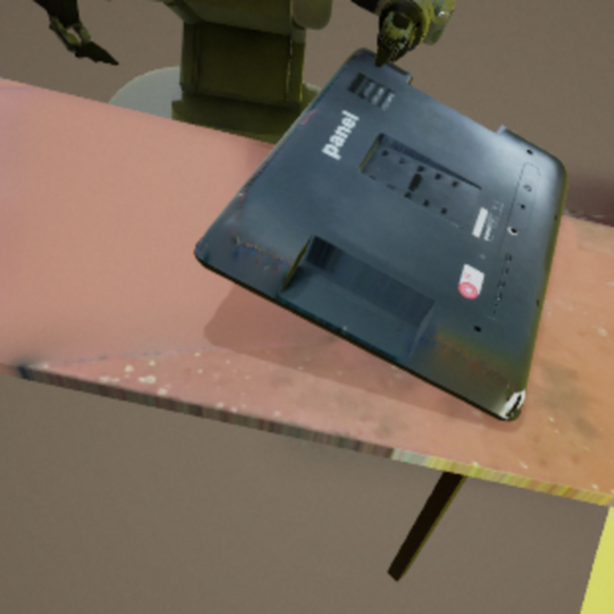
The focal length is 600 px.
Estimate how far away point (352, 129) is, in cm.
68.1
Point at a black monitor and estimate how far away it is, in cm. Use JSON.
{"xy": [346, 206], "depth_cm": 60.9}
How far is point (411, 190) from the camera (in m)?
0.673
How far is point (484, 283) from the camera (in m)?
0.627
